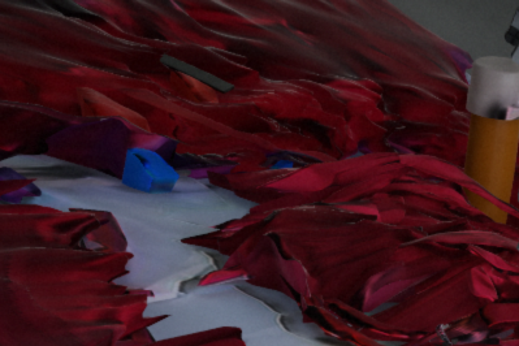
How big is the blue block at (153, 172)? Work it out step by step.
True span ≈ 6.5 cm
Endpoints: (124, 163), (176, 180)
Apparent span = √((176 − 124)² + (180 − 163)²) = 55 px
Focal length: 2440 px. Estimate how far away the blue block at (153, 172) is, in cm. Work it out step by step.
Depth = focal length × true span / apparent span = 2440 × 6.5 / 55 = 288.4 cm
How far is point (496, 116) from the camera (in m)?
2.759
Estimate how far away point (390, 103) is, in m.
3.210
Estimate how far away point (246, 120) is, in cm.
298.3
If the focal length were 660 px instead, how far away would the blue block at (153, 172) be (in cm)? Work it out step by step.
Depth = focal length × true span / apparent span = 660 × 6.5 / 55 = 78.0 cm
